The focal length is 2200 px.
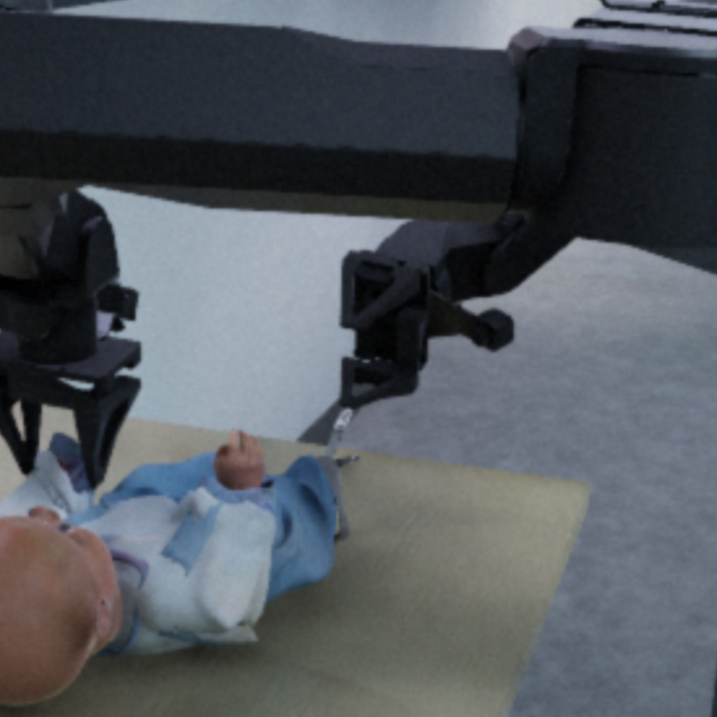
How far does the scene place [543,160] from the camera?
1162 mm

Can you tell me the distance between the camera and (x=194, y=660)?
1471mm

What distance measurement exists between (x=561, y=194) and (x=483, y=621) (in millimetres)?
510

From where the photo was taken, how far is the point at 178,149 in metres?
1.14

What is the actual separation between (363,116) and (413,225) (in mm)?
781

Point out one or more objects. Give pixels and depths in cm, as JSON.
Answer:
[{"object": "baby doll", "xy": [165, 556], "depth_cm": 142.0}]

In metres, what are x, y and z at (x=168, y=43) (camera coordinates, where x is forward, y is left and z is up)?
(1.138, 0.099, 0.164)

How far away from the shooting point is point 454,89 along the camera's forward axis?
3.775 ft

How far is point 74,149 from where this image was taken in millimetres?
1132

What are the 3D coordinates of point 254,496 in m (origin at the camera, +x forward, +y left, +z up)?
(1.452, 0.069, -0.091)

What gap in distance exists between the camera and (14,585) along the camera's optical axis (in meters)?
1.31

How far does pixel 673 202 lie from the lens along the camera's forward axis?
1.15 metres

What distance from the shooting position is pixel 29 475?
1.57 metres
